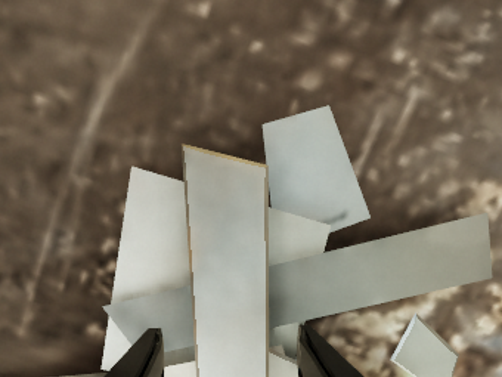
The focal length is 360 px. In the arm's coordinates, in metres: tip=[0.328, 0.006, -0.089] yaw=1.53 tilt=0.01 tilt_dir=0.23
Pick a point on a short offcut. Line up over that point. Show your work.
Short offcut: at (425, 348)
Where the gripper would land: (231, 324)
Error right in the picture ≈ 0.078 m
Error up in the picture ≈ -0.021 m
Picture right, in the arm's axes = (cos(yaw), sin(yaw)) = (cos(1.53), sin(1.53)) = (0.041, 0.999)
Picture up, in the arm's axes = (-sin(yaw), cos(yaw)) = (-0.999, 0.041)
Move = error right * picture right + error up * picture up = 0.078 * (0.041, 0.999) + (-0.021) * (-0.999, 0.041) = (0.024, 0.077) m
Goal = tip + move = (0.328, 0.006) + (0.024, 0.077) = (0.352, 0.083) m
Distance to move = sqrt(0.024^2 + 0.077^2) = 0.081 m
Lined up to begin with (within 0.02 m)? 0.081 >= 0.02, so no
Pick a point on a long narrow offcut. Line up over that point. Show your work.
Long narrow offcut: at (335, 277)
Where the gripper would land: (231, 324)
Error right in the picture ≈ 0.037 m
Error up in the picture ≈ 0.016 m
Picture right, in the arm's axes = (cos(yaw), sin(yaw)) = (cos(1.53), sin(1.53)) = (0.041, 0.999)
Picture up, in the arm's axes = (-sin(yaw), cos(yaw)) = (-0.999, 0.041)
Move = error right * picture right + error up * picture up = 0.037 * (0.041, 0.999) + 0.016 * (-0.999, 0.041) = (-0.014, 0.038) m
Goal = tip + move = (0.328, 0.006) + (-0.014, 0.038) = (0.314, 0.044) m
Distance to move = sqrt((-0.014)^2 + 0.038^2) = 0.040 m
Lined up to begin with (within 0.02 m)? 0.040 >= 0.02, so no
